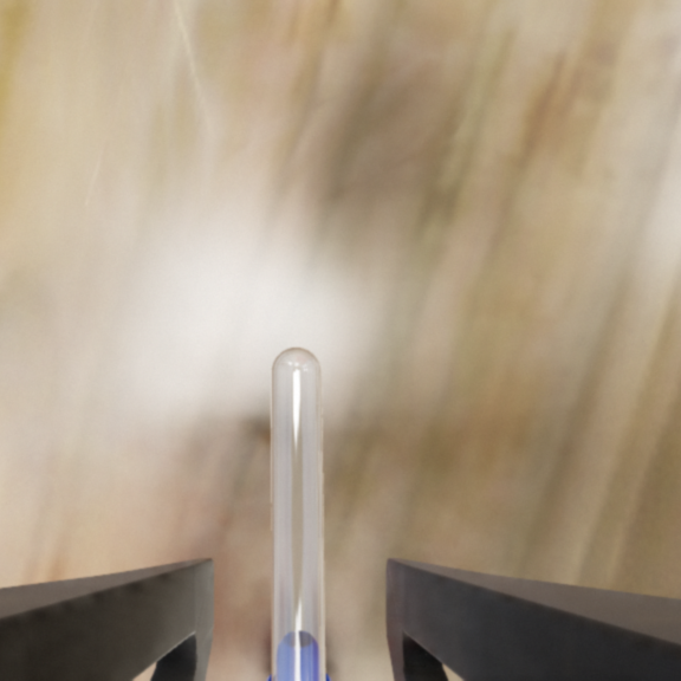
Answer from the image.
(1) In end-effector terms, how much left/right and up/down until the tool tip points at the blue capped test tube seen at column 293, row 539, in mm?
Solution: Left: 1 mm; up: 5 mm.
(2) Which direction and how far sideways to align the fingertips with pixel column 673, row 50, in mm?
Solution: Right: 88 mm.
(3) If the gripper moves 24 mm in the direction it points, is it still short of the blue capped test tube seen at column 293, row 539, or not? Answer yes or no.
Solution: No.
(4) Based on the wrist camera, what up or down move of the end effector aligns it with pixel column 673, row 50, in mm?
Solution: Up: 116 mm.
(5) How far does the TCP still need to travel forward to reach the level of pixel column 673, row 50, in mm?
Solution: About 25 mm.
